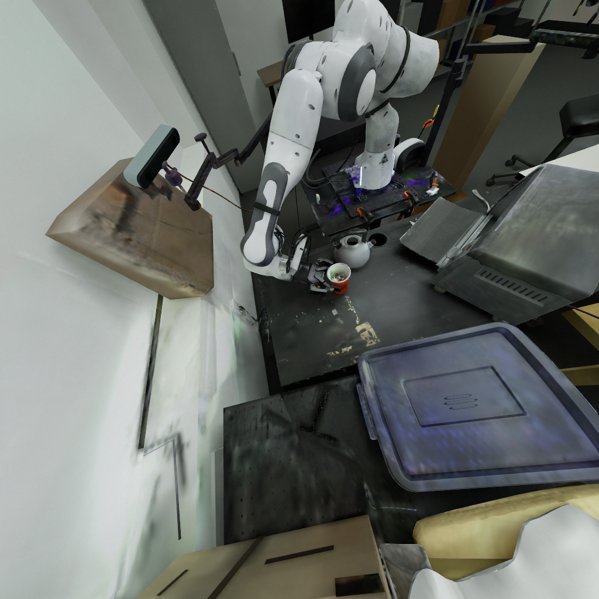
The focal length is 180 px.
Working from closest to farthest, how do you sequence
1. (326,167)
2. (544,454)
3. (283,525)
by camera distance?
1. (544,454)
2. (283,525)
3. (326,167)

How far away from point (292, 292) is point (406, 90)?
2.340 ft

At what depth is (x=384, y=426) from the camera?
378 mm

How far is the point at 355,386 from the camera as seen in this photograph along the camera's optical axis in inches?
18.49

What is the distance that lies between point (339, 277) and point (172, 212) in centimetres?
74.1

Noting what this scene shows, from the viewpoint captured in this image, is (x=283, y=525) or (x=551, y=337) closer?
(x=283, y=525)

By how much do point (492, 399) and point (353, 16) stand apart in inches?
32.11

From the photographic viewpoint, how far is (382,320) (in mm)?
607

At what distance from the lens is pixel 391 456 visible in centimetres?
34.7

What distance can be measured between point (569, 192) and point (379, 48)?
57.4cm

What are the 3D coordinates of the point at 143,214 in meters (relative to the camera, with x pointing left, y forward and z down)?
(0.531, 0.621, -0.288)

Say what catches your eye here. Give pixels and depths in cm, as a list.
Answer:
- grey kettle (344, 254): 67.5 cm
- grey mini oven (526, 271): 39.0 cm
- blue grey bin lid (450, 431): 35.4 cm
- red plastic cup (332, 269): 62.9 cm

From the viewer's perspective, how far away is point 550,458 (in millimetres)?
304

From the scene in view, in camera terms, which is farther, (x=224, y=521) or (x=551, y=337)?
(x=551, y=337)

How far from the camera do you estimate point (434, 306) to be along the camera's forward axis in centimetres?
59.5

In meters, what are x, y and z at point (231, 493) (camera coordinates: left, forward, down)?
(0.157, 0.423, 0.450)

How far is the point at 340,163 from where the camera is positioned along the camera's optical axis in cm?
102.3

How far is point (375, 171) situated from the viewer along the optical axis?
772mm
